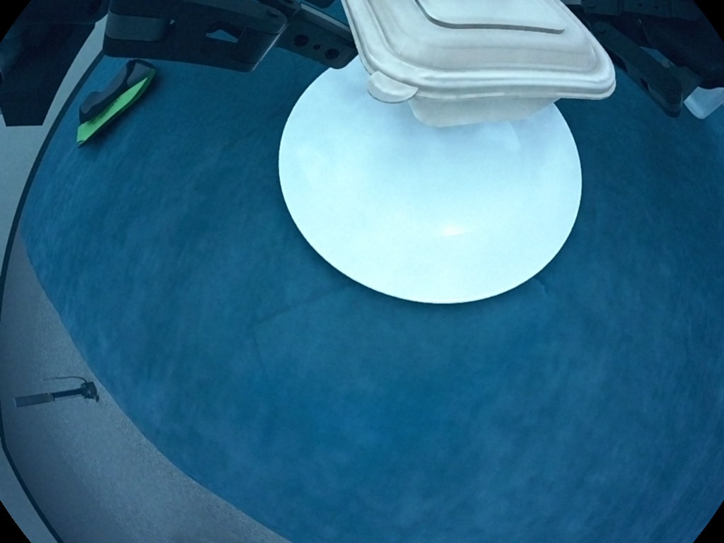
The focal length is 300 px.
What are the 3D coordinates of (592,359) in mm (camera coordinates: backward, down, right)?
(-146, 58, 151)

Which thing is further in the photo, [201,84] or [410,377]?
[201,84]

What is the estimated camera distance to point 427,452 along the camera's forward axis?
15.4 centimetres

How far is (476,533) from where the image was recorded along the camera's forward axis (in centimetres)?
13.7

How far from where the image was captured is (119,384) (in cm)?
19.2

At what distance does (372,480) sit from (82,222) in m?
0.391

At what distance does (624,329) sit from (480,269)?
0.124 m

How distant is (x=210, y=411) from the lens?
0.176 m

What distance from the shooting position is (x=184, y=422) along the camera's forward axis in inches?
6.99

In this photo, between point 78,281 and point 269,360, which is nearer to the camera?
point 269,360

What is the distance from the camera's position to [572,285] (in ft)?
0.511

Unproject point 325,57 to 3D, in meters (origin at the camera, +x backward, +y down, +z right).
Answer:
(-0.105, -0.093, -0.016)

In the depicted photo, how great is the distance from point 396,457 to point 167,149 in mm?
313

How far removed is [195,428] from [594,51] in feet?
1.109

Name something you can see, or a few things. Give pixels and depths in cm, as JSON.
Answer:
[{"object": "beige container", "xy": [451, 107], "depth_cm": 11.3}]

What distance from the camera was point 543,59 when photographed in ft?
0.256

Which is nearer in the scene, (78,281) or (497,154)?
(497,154)

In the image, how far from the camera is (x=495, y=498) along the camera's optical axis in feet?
0.462
